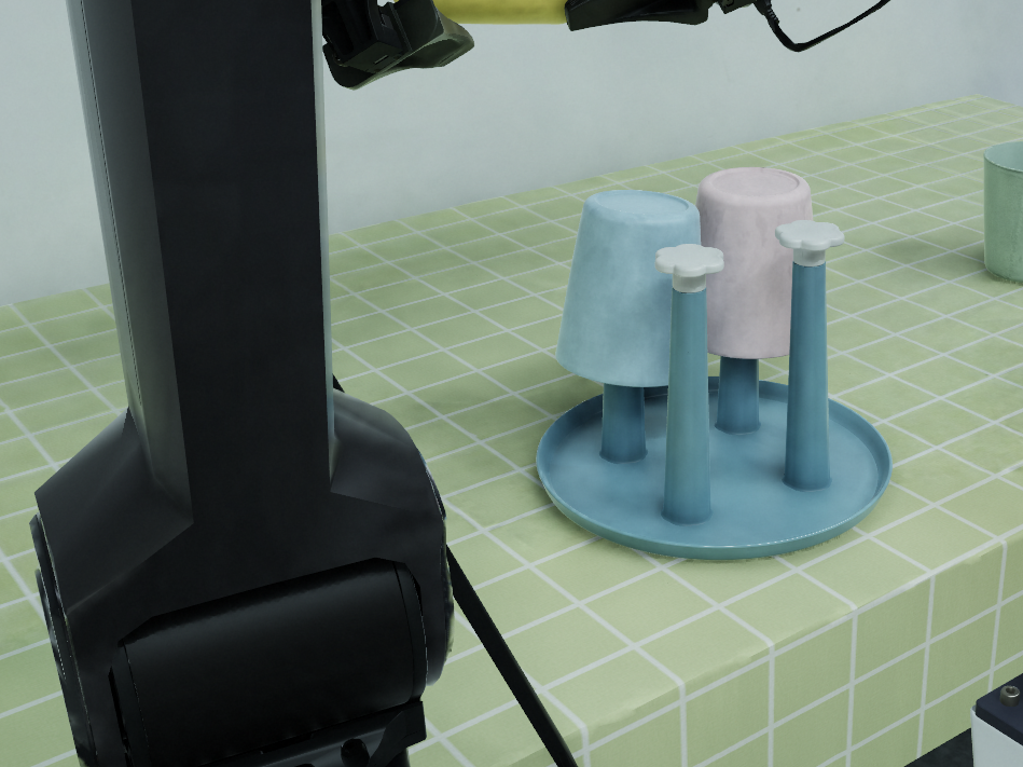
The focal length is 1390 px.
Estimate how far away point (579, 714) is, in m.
0.555
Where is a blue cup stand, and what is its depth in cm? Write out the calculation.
Location: (788, 483)
Endpoints: (667, 247), (735, 559)
Size in the image = √((735 − 667)² + (559 − 247)²) = 319 px
Physical size ≈ 14.7 cm
Distance = focal length × physical size / size in the image = 1390 × 14.7 / 319 = 64.1 cm
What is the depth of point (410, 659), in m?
0.354
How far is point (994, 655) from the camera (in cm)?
70.2
